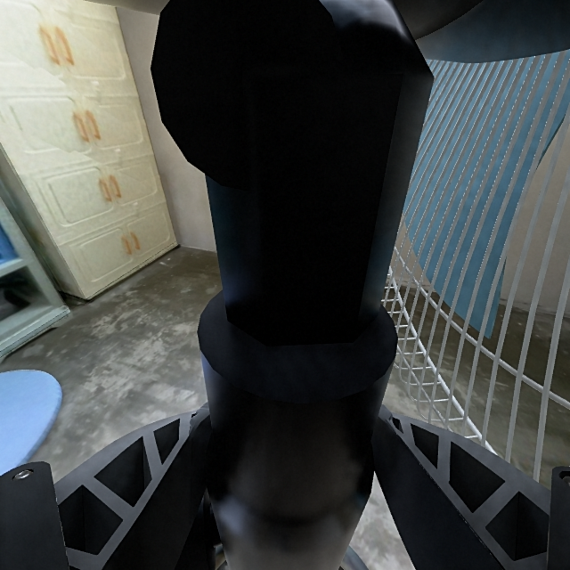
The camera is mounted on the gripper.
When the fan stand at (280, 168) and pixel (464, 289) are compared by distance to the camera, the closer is the fan stand at (280, 168).
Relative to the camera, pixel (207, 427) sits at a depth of 0.08 m.
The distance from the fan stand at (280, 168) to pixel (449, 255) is 0.18 m.
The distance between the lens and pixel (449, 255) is 0.18 m.
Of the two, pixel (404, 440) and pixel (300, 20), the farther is pixel (404, 440).
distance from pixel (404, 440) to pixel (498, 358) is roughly 0.04 m
